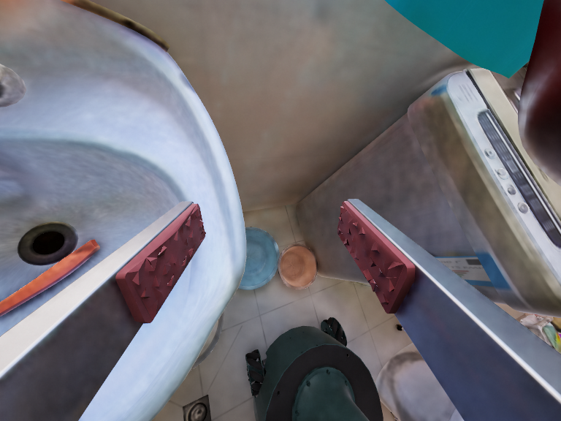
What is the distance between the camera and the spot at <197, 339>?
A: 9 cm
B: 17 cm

B

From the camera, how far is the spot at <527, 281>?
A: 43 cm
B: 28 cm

B

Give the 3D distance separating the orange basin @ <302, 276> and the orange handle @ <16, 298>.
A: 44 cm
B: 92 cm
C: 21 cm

B

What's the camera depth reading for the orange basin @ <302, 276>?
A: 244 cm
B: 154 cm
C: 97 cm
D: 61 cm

C

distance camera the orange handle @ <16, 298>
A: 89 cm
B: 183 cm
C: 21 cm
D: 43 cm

C

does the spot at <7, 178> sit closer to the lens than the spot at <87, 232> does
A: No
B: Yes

B

